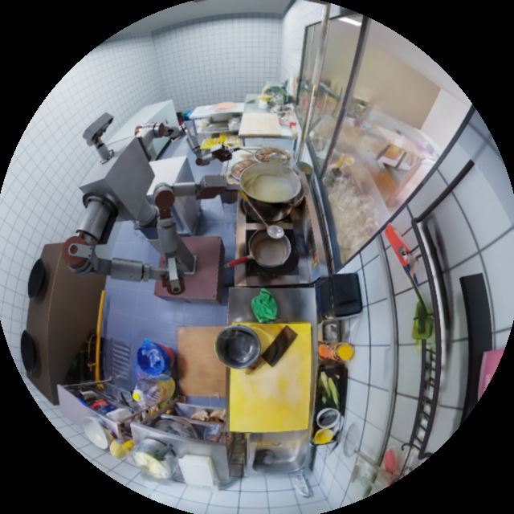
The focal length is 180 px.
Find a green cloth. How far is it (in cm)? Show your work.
Position in the image: (267, 307)
Opposite edges: (260, 292), (267, 321)
Apparent size = sqrt((267 - 260)^2 + (321 - 292)^2) = 30 px
Actual size ≈ 15.5 cm
Distance from the camera = focal length * actual size / apparent size = 180 * 15.5 / 30 = 93.0 cm
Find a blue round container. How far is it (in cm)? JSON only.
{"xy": [161, 357], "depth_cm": 130.2}
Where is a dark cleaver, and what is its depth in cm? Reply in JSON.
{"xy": [277, 349], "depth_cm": 80.3}
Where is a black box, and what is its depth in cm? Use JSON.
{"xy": [345, 299], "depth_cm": 61.2}
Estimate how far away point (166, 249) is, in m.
0.628
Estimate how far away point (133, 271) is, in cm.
55.4
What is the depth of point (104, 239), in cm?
50.0
